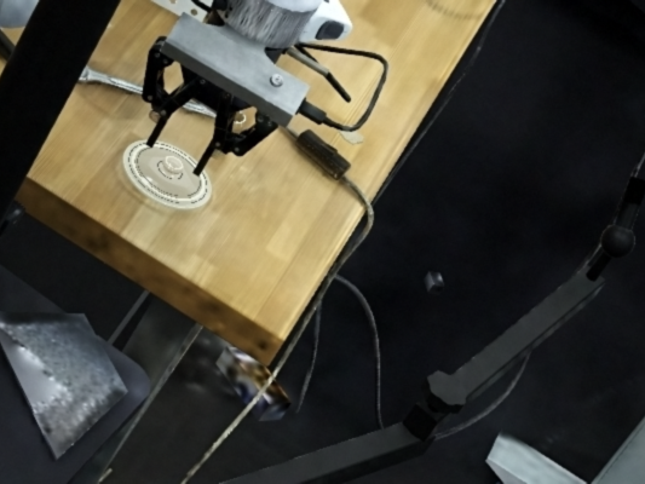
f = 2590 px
> Depth to the clear container at <156, 170>, please. In m, please. A rough figure will do. Number only.
2.5
> Tell me which of point <577, 426> and the inline cord switch at <329, 163> sits nearer to the lens.
inline cord switch at <329, 163>
> Give me the depth of point <413, 174>. In m, please. A rough figure will do. Number only.
4.1
> Given point <425, 159> and point <419, 425>, return the one closer to the camera.
point <419, 425>
